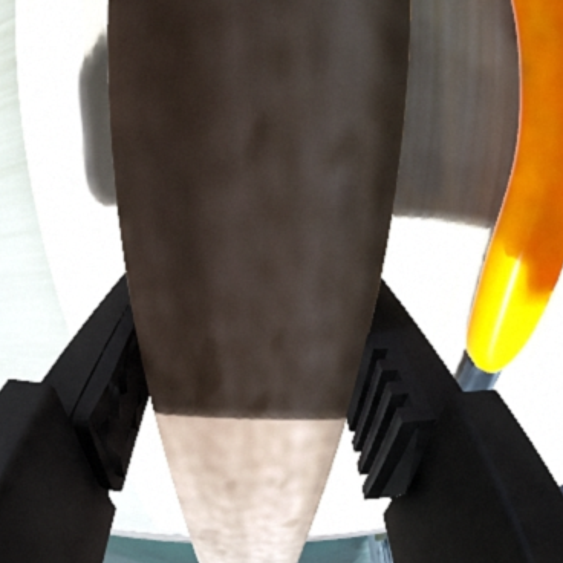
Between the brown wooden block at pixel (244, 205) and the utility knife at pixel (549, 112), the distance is 9.3 centimetres.
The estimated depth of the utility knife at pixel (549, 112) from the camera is 7.2 centimetres.
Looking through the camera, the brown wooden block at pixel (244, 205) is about 3.7 centimetres away.
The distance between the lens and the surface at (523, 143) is 8.4 centimetres.
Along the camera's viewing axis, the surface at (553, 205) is 8.2 centimetres out.
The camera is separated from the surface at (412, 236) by 10.3 centimetres.
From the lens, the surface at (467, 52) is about 7.8 centimetres away.
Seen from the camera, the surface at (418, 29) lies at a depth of 7.6 centimetres.
